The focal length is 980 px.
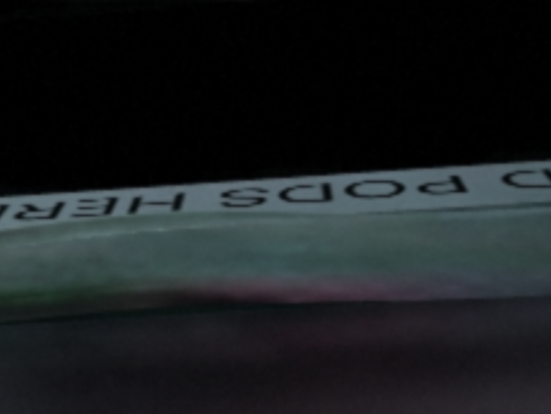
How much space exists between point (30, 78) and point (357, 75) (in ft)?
0.180

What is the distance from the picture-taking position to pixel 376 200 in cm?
8.7

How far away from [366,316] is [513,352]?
0.010 meters

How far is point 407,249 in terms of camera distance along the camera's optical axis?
70 millimetres

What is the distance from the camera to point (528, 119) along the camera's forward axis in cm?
11.3

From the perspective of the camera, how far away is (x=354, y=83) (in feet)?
0.450

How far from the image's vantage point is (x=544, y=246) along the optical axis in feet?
0.229

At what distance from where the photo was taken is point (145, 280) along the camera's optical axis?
0.069 metres

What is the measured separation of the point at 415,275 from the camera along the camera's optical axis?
6.8 centimetres

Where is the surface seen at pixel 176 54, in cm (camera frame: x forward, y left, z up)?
(17.1, 1.7, 2.6)

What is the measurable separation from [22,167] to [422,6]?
12.0 centimetres

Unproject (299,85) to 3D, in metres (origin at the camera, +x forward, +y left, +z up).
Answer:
(0.138, -0.003, 0.017)

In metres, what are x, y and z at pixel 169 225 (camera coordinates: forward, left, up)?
(0.075, 0.008, -0.001)

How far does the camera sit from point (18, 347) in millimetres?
66

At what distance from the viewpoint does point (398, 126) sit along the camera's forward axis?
0.114 meters

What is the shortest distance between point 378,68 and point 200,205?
64mm

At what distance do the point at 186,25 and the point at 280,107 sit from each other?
0.083 m
